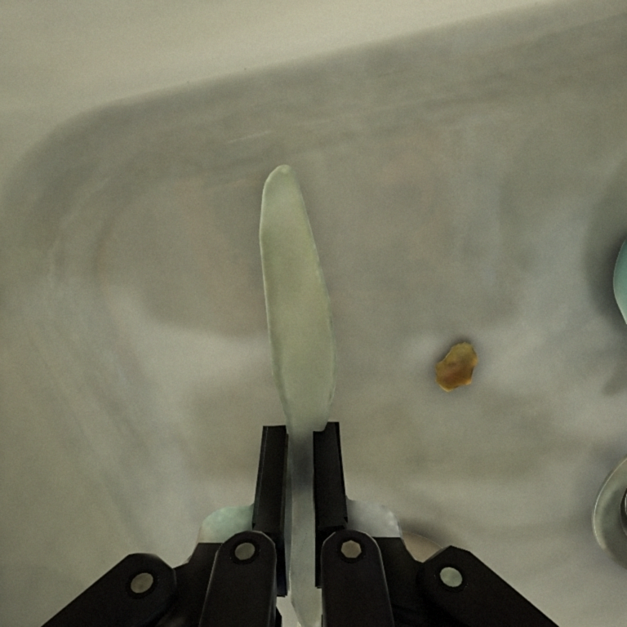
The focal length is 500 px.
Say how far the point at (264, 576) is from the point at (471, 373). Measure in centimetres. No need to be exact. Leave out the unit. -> 12
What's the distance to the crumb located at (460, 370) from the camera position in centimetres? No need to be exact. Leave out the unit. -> 19
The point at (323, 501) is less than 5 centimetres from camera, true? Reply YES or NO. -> NO
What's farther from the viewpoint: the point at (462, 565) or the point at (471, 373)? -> point at (471, 373)
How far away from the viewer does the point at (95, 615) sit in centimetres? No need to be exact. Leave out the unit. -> 9
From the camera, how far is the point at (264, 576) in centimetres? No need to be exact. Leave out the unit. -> 9
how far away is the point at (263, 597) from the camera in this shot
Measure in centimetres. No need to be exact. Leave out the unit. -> 9
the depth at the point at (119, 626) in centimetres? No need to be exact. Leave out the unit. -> 8
